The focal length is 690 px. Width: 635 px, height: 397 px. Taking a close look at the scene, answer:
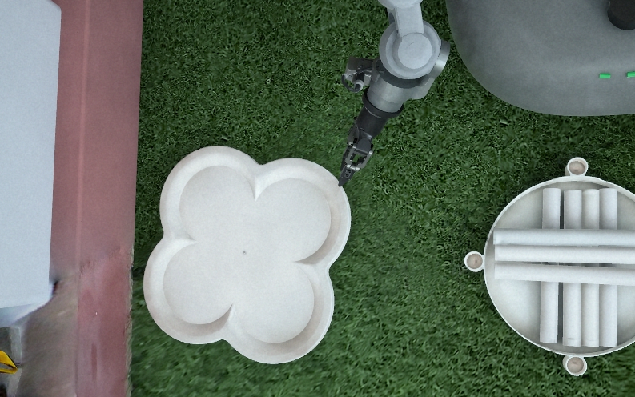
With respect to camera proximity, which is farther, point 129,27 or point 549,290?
point 129,27

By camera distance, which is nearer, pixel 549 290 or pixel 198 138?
pixel 549 290

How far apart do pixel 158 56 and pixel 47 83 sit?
293mm

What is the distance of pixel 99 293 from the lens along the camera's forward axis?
136.4 centimetres

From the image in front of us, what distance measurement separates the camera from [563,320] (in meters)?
1.243

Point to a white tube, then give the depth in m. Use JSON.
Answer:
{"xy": [549, 320], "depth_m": 1.238}

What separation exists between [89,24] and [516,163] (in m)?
0.878

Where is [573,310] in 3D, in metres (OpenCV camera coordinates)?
(0.454, 0.200, 1.231)

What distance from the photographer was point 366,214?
1.378m

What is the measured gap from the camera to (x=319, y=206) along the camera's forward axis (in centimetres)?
138.2

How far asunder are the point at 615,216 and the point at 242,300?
0.723 meters

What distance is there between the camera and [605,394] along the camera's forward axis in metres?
1.230

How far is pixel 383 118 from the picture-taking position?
1.155 m

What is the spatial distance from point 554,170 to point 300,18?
23.94 inches

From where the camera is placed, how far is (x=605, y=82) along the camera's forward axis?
1.076 m

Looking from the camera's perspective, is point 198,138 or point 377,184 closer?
point 377,184

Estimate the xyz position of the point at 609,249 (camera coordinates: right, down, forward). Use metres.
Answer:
(0.505, 0.088, 1.206)

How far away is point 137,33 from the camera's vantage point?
154.7cm

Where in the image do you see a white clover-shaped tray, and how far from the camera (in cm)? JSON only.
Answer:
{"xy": [286, 230], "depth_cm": 139.4}
